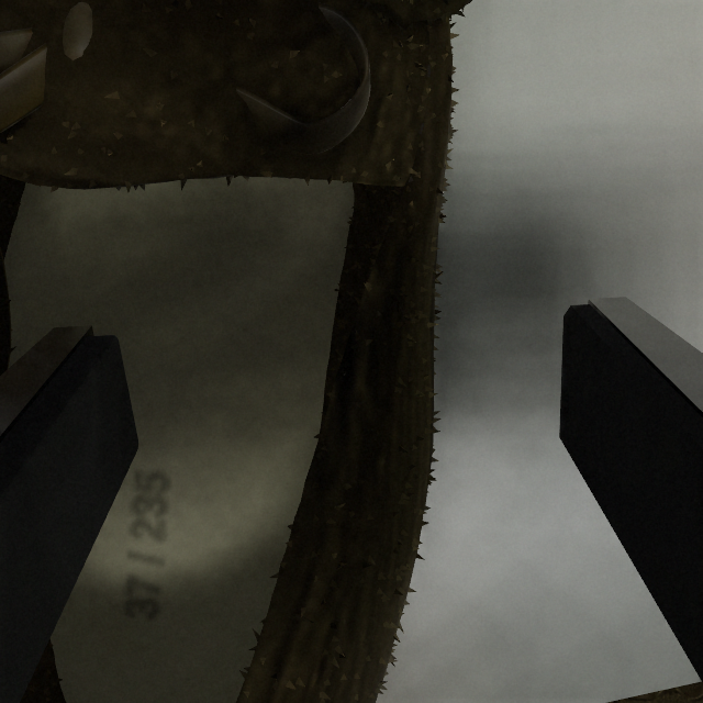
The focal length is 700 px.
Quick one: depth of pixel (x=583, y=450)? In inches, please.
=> 2.8 inches
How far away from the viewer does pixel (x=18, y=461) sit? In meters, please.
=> 0.051 meters
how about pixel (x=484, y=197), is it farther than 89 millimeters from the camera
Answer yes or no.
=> yes
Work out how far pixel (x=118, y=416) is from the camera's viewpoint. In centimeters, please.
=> 7.3 centimeters
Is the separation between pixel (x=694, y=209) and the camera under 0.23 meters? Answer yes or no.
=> yes
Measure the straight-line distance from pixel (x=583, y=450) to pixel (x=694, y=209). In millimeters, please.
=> 107 millimeters
